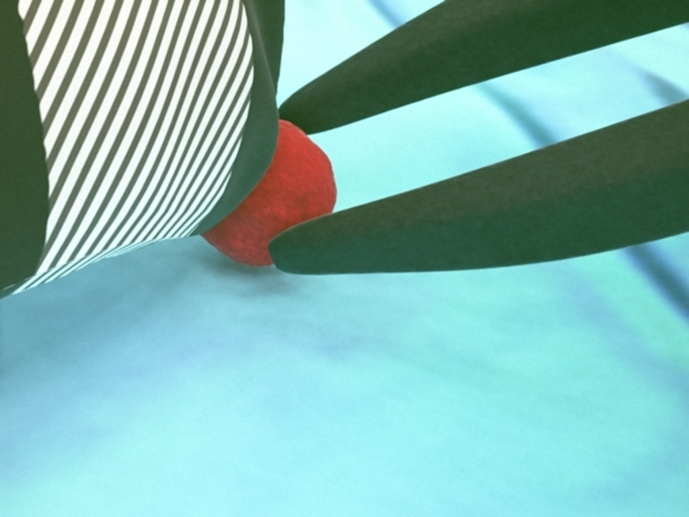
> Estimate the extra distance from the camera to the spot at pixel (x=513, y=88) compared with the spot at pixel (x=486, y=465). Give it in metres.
0.206
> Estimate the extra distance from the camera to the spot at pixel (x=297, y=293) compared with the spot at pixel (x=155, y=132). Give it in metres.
0.113
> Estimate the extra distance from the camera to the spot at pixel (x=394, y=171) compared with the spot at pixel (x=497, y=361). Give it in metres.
0.089
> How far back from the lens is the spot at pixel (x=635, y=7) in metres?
0.521
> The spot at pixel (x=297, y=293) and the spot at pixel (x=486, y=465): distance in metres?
0.075
